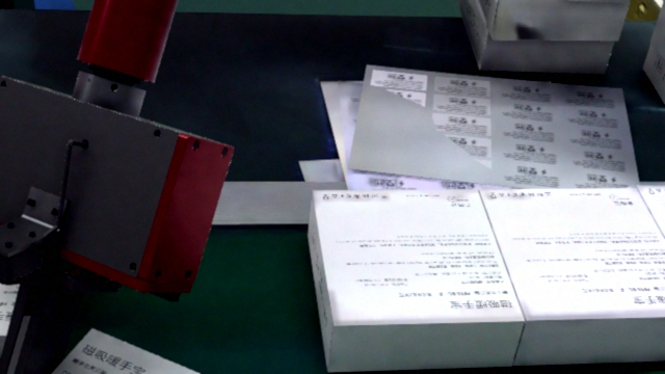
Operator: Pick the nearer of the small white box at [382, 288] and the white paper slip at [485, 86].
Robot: the small white box
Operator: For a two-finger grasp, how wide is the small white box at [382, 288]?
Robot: 5.0 inches
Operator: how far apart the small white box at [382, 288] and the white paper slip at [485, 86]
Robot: 13.1 inches
